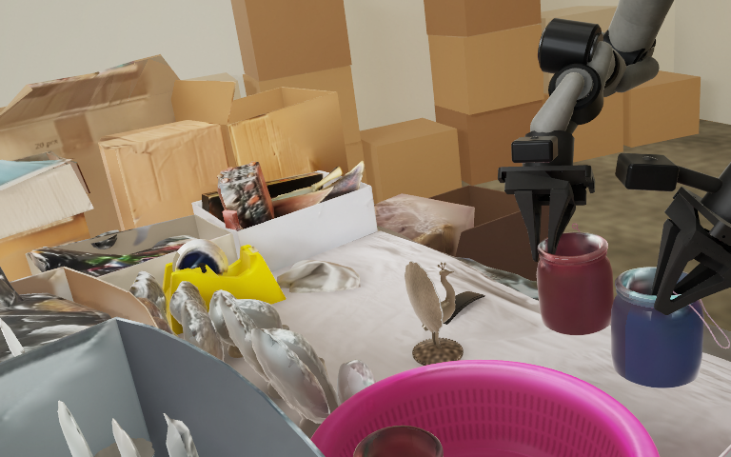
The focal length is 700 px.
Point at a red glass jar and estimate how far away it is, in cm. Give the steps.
Location: (570, 298)
Opposite edges: (536, 281), (612, 277)
Size in pixels = √((612 - 536)² + (281 - 277)²) = 76 px
True size ≈ 8.1 cm
Depth = focal length · true size / size in pixels = 700 · 8.1 / 76 = 74.6 cm
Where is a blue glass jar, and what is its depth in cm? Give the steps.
Location: (644, 356)
Opposite edges: (615, 289), (696, 376)
Size in pixels = √((696 - 615)² + (376 - 289)²) = 119 px
True size ≈ 11.1 cm
Depth = focal length · true size / size in pixels = 700 · 11.1 / 119 = 65.3 cm
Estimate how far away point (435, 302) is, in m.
0.856
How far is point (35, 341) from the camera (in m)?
0.844
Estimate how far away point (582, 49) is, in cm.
79.5
